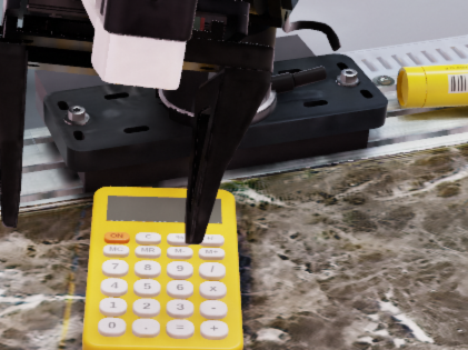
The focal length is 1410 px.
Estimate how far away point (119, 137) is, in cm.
81.7
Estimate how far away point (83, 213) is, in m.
0.806
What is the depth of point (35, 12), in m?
0.591
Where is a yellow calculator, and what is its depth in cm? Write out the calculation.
Position in the image: (187, 305)
Edge pixels: (87, 274), (238, 278)
Apparent size = √((238 − 87)² + (278 − 274)²) = 151 px
True size ≈ 7.9 cm
Distance from the camera = focal length × true size ÷ apparent size = 1410 × 7.9 ÷ 151 = 73.8 cm
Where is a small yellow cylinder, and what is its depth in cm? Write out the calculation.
Position in the image: (414, 87)
Edge pixels: (431, 65), (433, 107)
Apparent size = √((433 − 431)² + (107 − 65)²) = 42 px
True size ≈ 2.6 cm
Distance from the camera = focal length × true size ÷ apparent size = 1410 × 2.6 ÷ 42 = 87.3 cm
